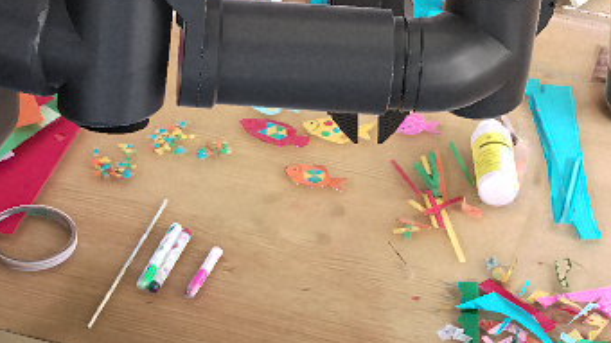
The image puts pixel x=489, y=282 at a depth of 2.98 m.
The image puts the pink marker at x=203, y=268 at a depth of 2.99 m.
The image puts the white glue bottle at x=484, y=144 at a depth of 3.09 m.
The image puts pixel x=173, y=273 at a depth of 3.00 m.
